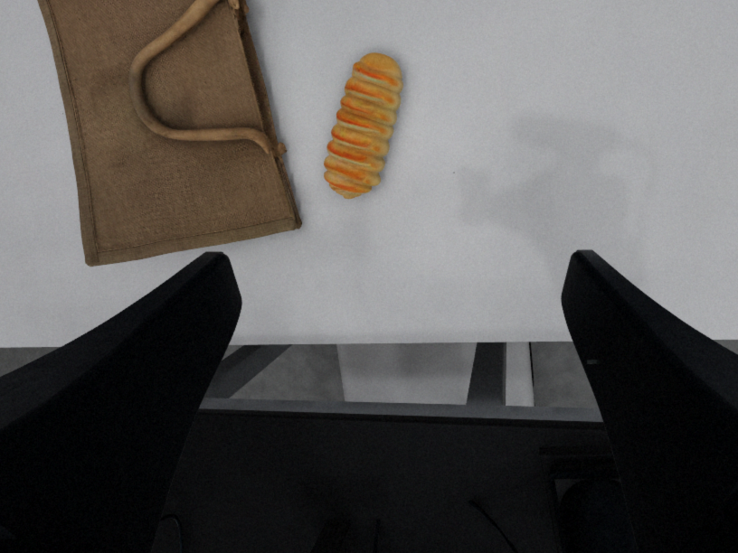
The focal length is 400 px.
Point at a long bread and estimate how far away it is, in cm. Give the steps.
Location: (351, 179)
Edges: (344, 197), (383, 54)
Size in pixels = √((383 − 344)² + (197 − 54)²) = 148 px
True size ≈ 16.3 cm
Depth = focal length × true size / size in pixels = 400 × 16.3 / 148 = 44.1 cm
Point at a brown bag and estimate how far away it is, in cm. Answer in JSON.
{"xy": [142, 62], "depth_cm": 45.2}
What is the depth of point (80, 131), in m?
0.49
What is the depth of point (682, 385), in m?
0.07
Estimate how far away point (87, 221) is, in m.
0.49
